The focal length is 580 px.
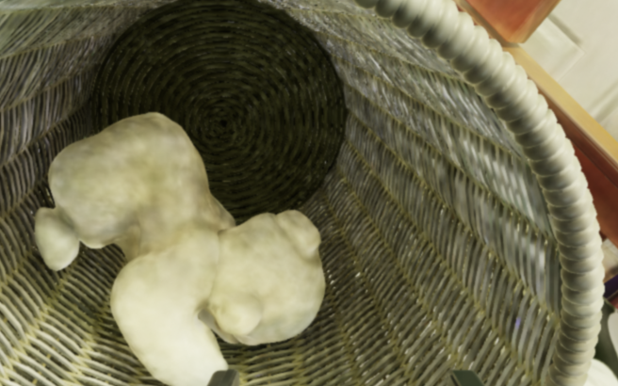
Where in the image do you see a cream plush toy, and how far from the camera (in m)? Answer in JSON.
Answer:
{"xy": [184, 233], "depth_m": 0.307}

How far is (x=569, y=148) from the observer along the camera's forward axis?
0.527ft

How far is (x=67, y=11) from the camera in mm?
260

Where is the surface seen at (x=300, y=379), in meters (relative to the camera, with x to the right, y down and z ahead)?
(-0.005, 0.111, 0.341)

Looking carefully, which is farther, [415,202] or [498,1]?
[498,1]

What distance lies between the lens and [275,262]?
30.7cm

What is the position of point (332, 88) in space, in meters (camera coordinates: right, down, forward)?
(0.017, -0.076, 0.424)

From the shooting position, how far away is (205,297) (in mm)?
303

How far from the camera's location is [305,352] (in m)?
0.352

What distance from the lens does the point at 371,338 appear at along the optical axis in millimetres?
327

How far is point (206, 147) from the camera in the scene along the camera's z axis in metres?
0.437

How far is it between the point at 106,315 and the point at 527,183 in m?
0.272

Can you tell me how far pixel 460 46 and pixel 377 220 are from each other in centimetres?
23.0

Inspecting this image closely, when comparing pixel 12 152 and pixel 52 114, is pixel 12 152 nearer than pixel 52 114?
Yes

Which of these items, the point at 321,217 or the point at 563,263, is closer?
the point at 563,263

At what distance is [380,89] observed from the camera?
31.5cm

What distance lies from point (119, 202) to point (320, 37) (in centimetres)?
16.7

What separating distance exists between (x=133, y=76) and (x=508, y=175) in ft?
0.955
